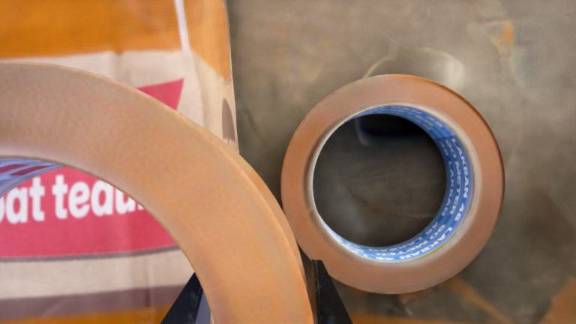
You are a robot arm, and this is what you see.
The real-world distance between the surface at column 209, row 44 and the surface at column 64, row 64 is approximately 73 mm.
Comparing the brown tape roll located at column 34, row 134 with the surface at column 73, row 244, the nearer to the camera is the brown tape roll located at column 34, row 134.
The brown tape roll located at column 34, row 134 and the surface at column 73, row 244 sit about 115 mm from each other.
The camera depth at the surface at column 85, row 269 is 201 mm.
